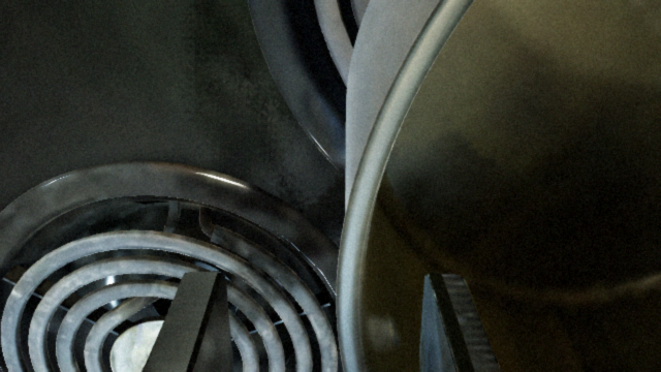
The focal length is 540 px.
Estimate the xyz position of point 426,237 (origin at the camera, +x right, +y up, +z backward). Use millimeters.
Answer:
(36, -19, -207)

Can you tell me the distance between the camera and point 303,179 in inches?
8.41

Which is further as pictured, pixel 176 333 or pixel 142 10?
pixel 142 10

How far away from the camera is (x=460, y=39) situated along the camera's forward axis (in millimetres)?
175

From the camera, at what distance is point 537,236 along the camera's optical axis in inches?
8.08

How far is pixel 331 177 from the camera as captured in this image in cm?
21.3

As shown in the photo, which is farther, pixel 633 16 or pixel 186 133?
pixel 186 133

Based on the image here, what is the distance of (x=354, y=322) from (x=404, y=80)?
4.0cm

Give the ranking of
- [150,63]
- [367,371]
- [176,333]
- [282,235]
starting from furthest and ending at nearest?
[282,235] > [150,63] > [367,371] > [176,333]

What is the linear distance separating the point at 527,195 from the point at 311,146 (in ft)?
0.268

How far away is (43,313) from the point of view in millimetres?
228

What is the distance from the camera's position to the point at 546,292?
0.216m

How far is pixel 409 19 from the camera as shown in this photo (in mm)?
88

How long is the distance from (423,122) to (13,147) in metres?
0.157

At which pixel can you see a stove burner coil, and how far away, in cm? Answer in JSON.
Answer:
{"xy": [131, 338], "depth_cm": 23.5}

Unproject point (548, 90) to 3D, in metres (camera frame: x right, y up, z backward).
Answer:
(0.073, 0.032, -0.181)

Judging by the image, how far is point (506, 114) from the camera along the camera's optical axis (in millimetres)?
184
